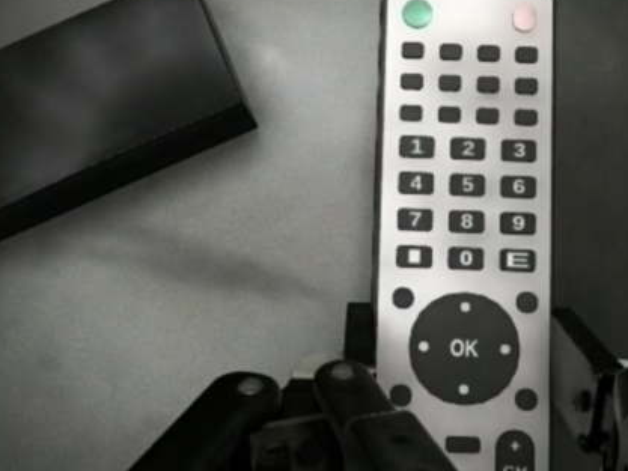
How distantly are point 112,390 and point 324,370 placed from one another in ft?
0.46

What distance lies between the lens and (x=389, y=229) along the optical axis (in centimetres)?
15.9

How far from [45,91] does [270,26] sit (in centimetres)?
8.7

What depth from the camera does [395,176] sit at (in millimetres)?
161

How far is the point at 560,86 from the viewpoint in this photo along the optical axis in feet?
0.76

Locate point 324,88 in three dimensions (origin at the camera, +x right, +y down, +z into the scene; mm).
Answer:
(4, -58, 237)

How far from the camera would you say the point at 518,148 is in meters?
0.16

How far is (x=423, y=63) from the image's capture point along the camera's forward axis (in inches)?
6.42

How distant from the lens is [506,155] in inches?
6.25

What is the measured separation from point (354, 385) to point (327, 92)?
149 mm

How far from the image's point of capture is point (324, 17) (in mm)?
240

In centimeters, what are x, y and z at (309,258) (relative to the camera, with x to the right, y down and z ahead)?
(-0.2, 0.9, 23.2)

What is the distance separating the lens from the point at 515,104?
16.1 centimetres

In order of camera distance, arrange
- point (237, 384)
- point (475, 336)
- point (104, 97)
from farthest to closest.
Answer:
point (104, 97), point (475, 336), point (237, 384)

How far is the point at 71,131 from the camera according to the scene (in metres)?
0.21

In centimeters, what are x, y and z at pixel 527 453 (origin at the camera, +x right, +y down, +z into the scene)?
(5.5, 5.6, 15.2)

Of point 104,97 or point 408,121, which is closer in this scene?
point 408,121

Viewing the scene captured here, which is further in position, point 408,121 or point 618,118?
point 618,118

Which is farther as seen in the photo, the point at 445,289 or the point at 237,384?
the point at 445,289

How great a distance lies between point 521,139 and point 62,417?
0.635 feet

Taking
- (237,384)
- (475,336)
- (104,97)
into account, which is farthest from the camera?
(104,97)

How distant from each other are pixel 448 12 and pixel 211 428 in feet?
0.41

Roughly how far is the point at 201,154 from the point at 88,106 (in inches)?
1.77
